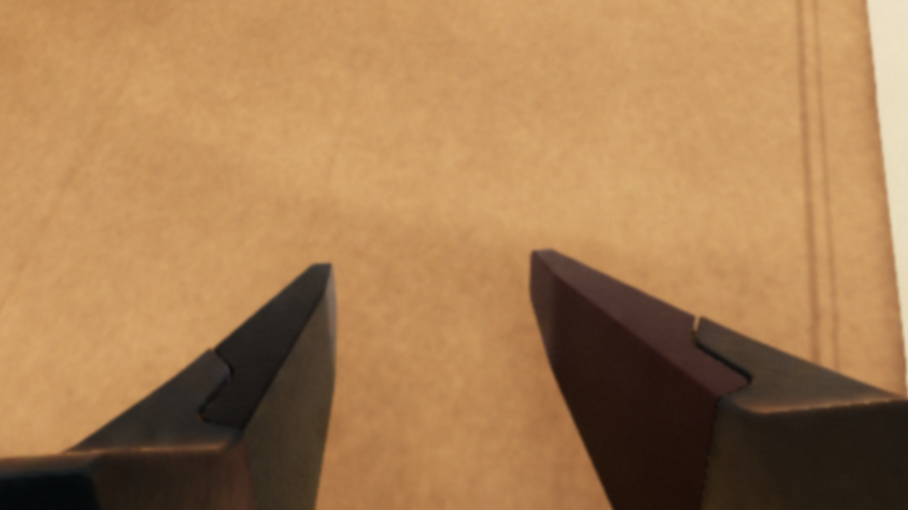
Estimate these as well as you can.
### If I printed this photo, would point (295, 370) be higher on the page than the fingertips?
no

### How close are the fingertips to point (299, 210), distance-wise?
60 millimetres

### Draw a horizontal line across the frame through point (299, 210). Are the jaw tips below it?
yes

